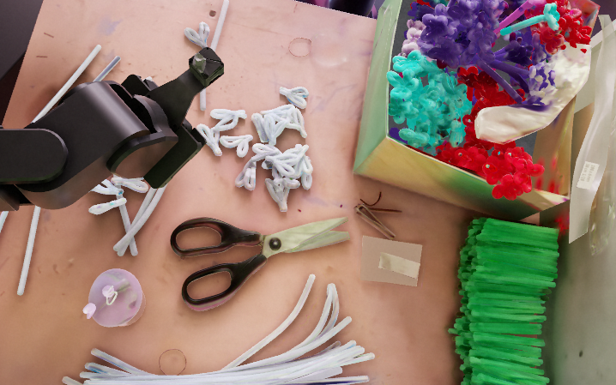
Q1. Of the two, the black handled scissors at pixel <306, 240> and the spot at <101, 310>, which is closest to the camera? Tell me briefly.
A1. The spot at <101, 310>, by the look of it.

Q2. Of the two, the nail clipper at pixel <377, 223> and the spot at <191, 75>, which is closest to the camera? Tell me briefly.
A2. The spot at <191, 75>, by the look of it.

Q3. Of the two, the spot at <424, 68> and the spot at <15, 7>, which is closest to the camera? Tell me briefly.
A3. The spot at <424, 68>, by the look of it.

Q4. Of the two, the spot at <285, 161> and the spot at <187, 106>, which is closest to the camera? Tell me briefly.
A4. The spot at <187, 106>, by the look of it.

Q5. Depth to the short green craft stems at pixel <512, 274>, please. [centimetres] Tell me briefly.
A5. Roughly 73.5 cm from the viewpoint.

